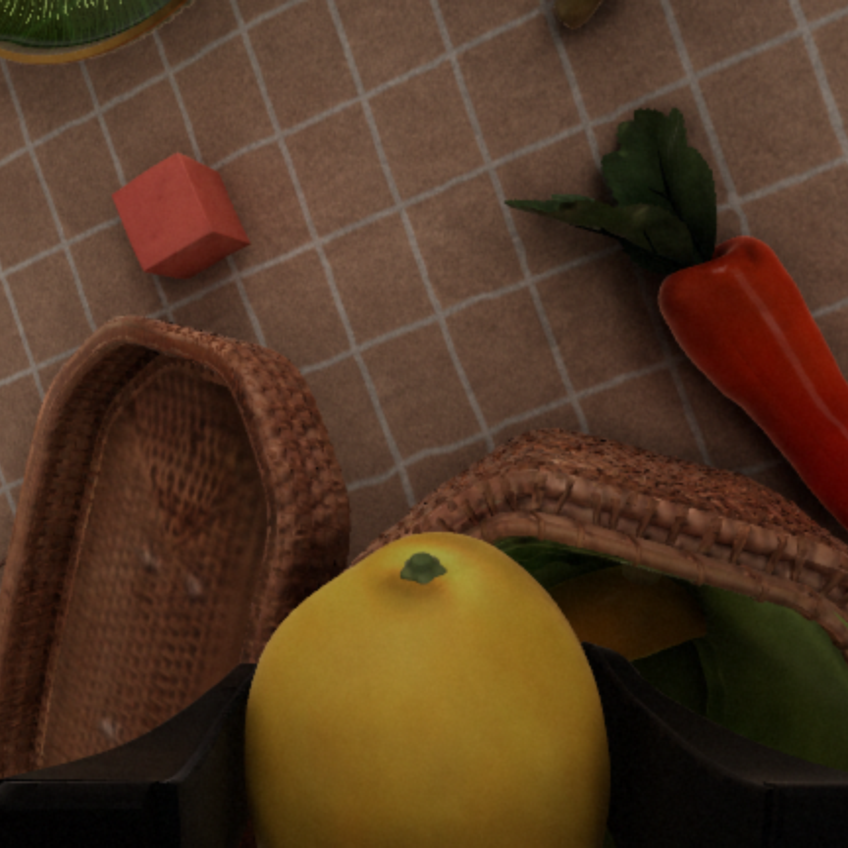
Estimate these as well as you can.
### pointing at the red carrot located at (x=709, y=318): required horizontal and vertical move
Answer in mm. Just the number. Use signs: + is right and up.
(+99, +76)

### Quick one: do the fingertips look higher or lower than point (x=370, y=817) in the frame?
higher

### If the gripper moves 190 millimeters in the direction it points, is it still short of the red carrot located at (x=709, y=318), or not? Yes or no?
no

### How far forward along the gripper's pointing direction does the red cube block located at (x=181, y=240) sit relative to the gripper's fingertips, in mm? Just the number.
176

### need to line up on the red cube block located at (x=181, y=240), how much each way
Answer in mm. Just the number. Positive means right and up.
(-89, +106)

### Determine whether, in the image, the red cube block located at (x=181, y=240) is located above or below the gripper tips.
above

